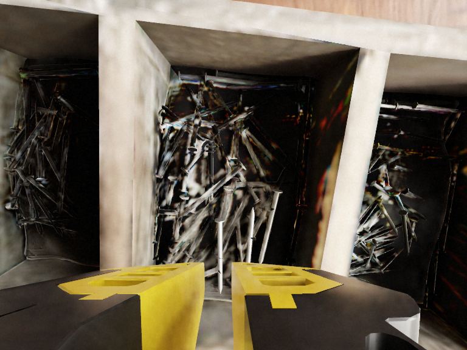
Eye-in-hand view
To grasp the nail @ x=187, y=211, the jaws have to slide left.
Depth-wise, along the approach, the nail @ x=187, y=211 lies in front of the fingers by 21mm.
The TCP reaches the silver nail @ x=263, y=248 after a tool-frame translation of 22mm to the right, 3mm up and 23mm forward.
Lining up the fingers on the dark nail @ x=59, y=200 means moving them 94mm to the left and 25mm up.
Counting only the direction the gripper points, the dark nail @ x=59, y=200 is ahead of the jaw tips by 40mm.
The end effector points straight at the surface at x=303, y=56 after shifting 36mm to the right and 92mm up.
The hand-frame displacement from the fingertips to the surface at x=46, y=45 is 87mm to the left, 105mm up and 29mm forward.
